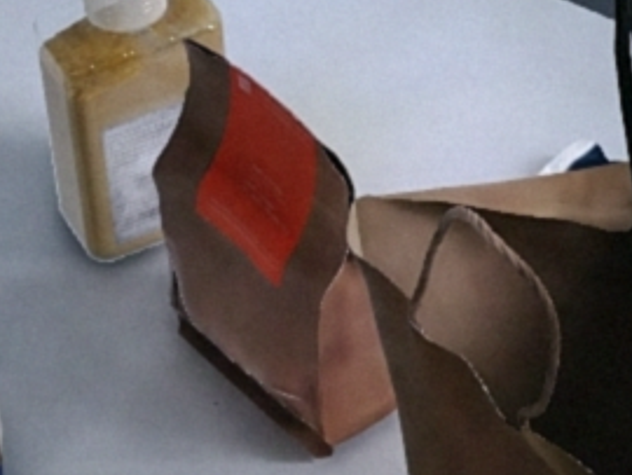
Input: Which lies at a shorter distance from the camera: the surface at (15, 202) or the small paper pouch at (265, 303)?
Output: the small paper pouch at (265, 303)
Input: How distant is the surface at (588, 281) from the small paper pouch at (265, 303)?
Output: 18.5 centimetres
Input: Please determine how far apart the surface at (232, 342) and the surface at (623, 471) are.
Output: 19.8 centimetres
